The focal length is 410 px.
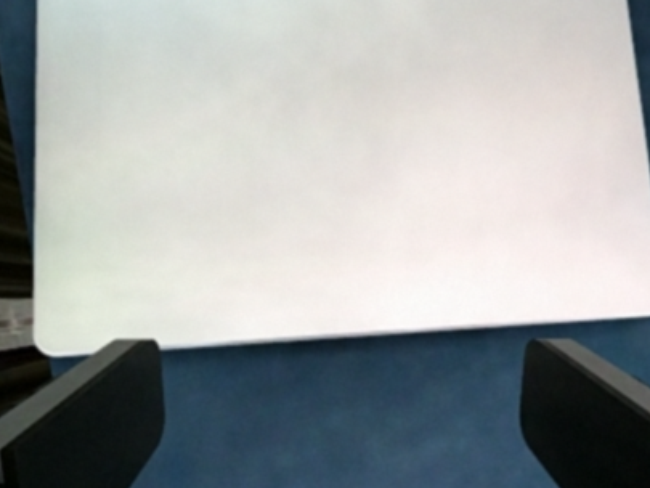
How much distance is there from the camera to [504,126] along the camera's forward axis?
20.5 centimetres

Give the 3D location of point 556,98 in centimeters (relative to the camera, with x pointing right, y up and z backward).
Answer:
(11.6, 7.2, -20.8)

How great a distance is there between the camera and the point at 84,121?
193mm

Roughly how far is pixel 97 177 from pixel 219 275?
70 mm

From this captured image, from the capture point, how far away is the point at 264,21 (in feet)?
0.673

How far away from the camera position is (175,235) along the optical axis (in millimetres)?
188

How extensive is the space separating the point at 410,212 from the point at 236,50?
11.3cm

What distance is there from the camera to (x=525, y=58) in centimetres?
21.0

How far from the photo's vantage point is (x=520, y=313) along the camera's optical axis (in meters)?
0.192

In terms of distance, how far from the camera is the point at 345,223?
193 millimetres

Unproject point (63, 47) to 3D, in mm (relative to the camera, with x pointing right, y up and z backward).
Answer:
(-120, 90, -198)

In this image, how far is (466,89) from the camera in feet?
0.676

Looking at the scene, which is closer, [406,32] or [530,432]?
[530,432]

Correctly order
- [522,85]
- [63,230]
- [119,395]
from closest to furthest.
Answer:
1. [119,395]
2. [63,230]
3. [522,85]

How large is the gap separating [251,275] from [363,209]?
0.197 feet

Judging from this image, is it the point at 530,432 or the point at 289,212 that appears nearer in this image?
the point at 530,432

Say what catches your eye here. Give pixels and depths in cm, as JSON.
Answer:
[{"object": "white laptop", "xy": [235, 66], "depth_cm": 20.1}]

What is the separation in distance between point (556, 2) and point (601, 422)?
9.12 inches
